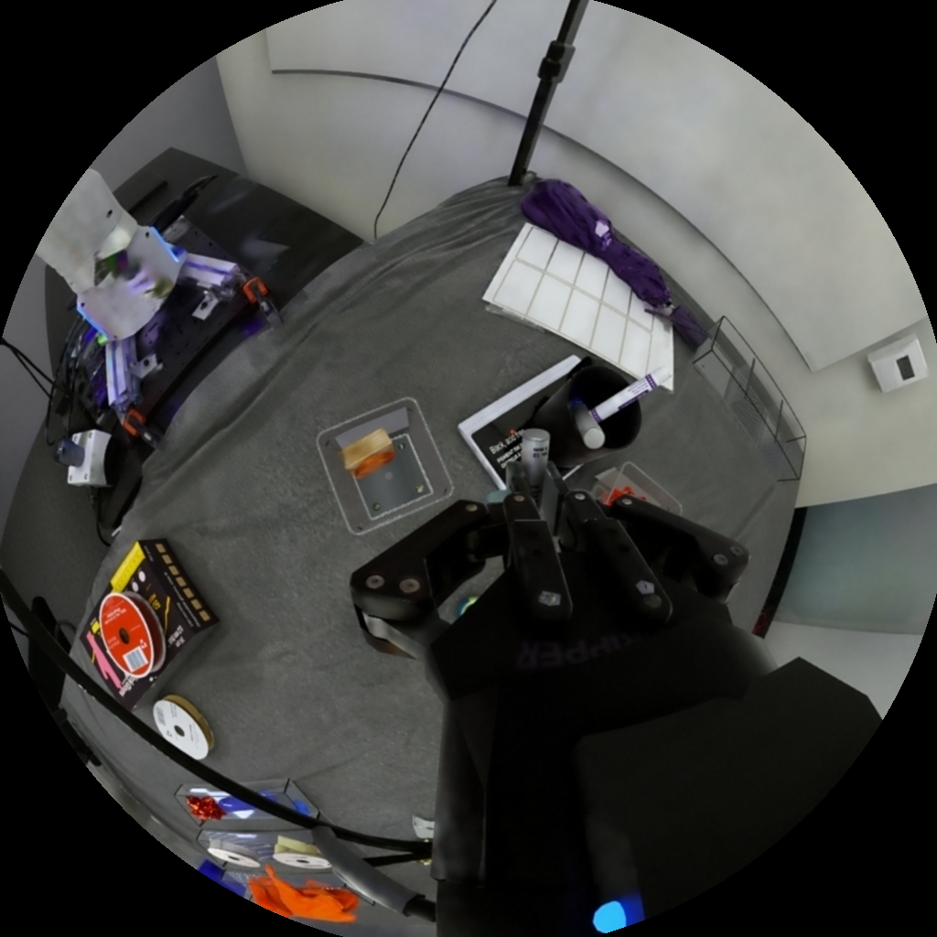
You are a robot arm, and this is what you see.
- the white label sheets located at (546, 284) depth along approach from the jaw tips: 0.36m
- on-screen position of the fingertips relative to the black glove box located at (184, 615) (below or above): above
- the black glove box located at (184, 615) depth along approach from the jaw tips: 0.01m
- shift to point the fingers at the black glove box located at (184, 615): 0.34m to the left; 0.17m down
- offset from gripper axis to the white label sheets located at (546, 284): 0.09m to the right; 0.15m up
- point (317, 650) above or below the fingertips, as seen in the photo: below
